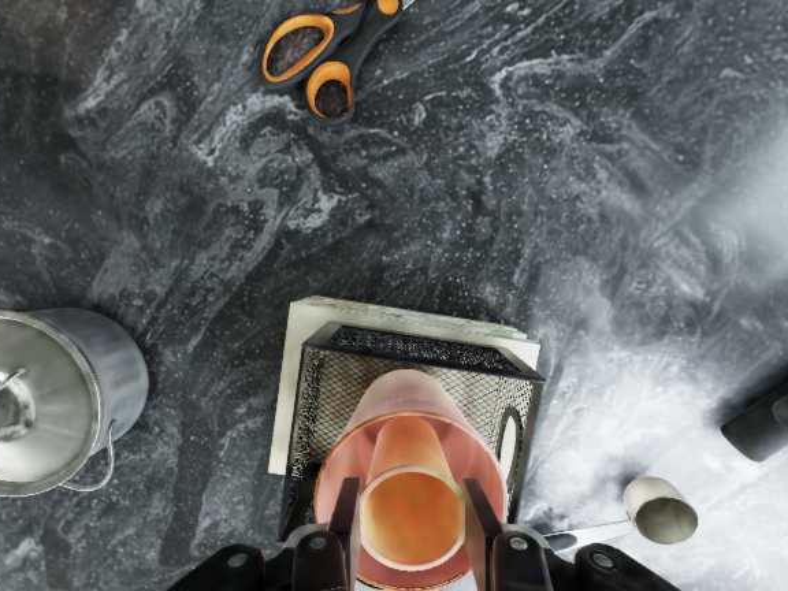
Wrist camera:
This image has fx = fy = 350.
can u tell if the small silver pot at [129, 385] is left or right of gripper
1: left
2: right
1
left or right for the black pen holder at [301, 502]
1: left
2: right
1
As seen by the hand camera, should the hand move up or down to line up on the scissors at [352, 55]?
1: up
2: down
1
I need to center on the scissors. Shift left or right?
1: right
2: left
2
Quick one: fingertip distance to the measuring scoop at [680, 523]?
1: 0.126 m
2: 0.266 m
2
If I want the jaws centered on the black pen holder vertically in the wrist view, how far up or down do I go?
1: 0.031 m down
2: 0.031 m up
1
Going 0.053 m along the direction the fingers point: short of the small silver pot at [129, 385] still?
1: Yes
2: No
1
Looking at this wrist-camera photo, should the end effector go up or down to be pointed right at the small silver pot at [129, 385]?
1: down
2: up
2
